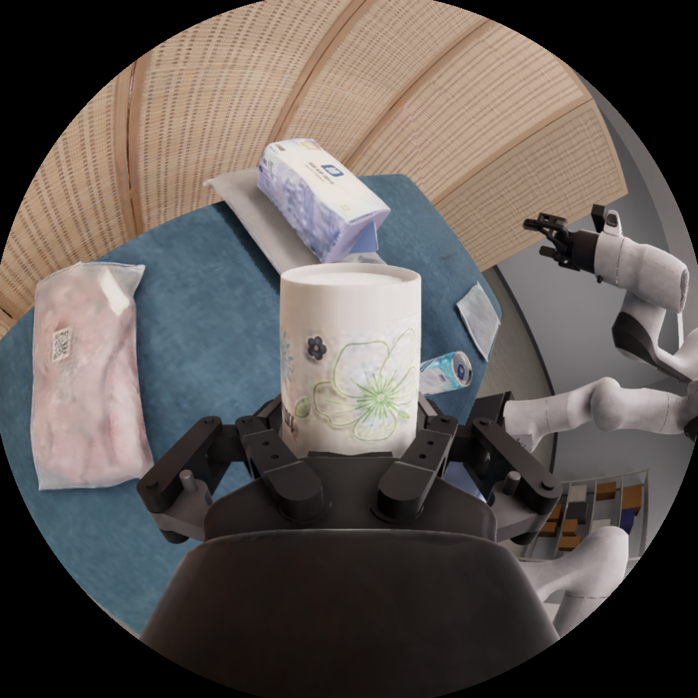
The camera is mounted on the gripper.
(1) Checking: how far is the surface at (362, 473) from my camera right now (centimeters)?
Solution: 7.3
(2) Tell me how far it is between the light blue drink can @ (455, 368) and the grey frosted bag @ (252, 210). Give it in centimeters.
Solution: 39.8
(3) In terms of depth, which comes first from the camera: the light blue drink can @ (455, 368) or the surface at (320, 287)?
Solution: surface at (320, 287)
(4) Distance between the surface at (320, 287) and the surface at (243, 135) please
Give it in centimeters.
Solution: 82.6
